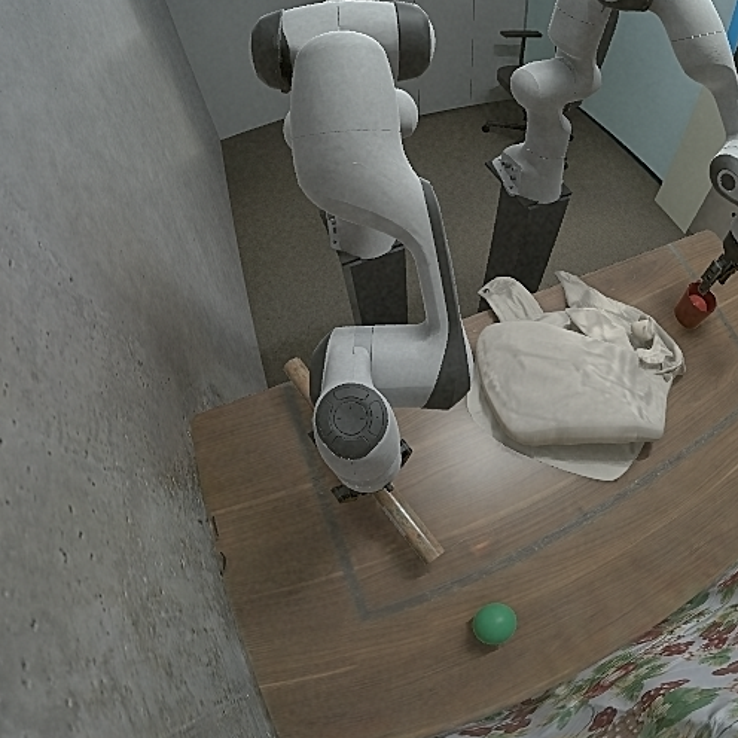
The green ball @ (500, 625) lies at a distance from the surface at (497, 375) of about 44 cm.
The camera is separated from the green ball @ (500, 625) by 57 cm.
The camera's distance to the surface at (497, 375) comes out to 78 cm.
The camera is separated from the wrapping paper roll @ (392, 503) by 67 cm.
